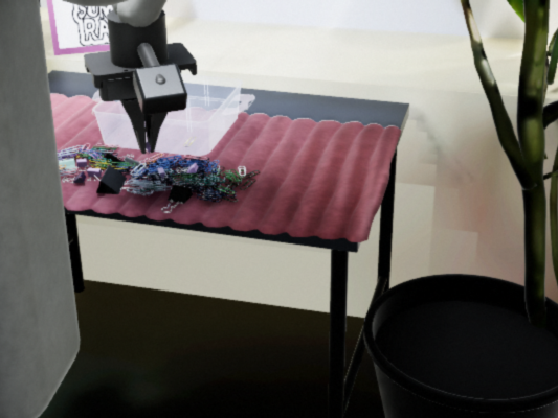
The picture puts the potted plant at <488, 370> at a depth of 1.220 m.
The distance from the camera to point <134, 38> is 0.939 m.
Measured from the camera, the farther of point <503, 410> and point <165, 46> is point <503, 410>.
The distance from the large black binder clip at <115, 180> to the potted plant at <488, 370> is 0.512 m.
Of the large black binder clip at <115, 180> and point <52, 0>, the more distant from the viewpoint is point <52, 0>.
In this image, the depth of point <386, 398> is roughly 1.227 m.
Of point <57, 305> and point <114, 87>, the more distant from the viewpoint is point <114, 87>.
